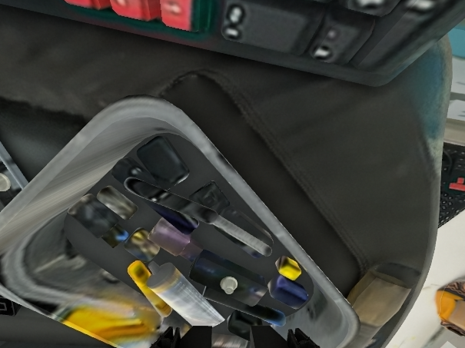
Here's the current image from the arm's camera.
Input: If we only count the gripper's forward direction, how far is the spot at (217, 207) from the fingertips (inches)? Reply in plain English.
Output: Depth-wise, along the approach, the spot at (217, 207) lies in front of the fingers by 1.4 inches.
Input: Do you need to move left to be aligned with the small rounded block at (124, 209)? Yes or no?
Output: yes
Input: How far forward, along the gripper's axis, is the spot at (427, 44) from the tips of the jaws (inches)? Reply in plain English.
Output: The forward offset of the spot at (427, 44) from the gripper's fingertips along the gripper's pointing direction is 0.9 inches.
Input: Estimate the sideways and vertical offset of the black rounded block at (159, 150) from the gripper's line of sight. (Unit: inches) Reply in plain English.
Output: Aiming the tool tip at the black rounded block at (159, 150) without moving forward requires 1.4 inches to the left and 3.2 inches up.
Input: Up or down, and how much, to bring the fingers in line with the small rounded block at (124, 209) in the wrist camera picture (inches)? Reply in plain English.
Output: In the wrist camera image, the vertical offset of the small rounded block at (124, 209) from the gripper's pointing line is 1.9 inches up.
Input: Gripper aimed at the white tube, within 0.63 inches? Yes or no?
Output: no
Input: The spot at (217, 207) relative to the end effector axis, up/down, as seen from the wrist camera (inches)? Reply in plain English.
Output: In the gripper's frame, the spot at (217, 207)'s up/down displacement from the approach line is 1.9 inches up.
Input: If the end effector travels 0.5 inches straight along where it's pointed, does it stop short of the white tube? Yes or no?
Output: yes
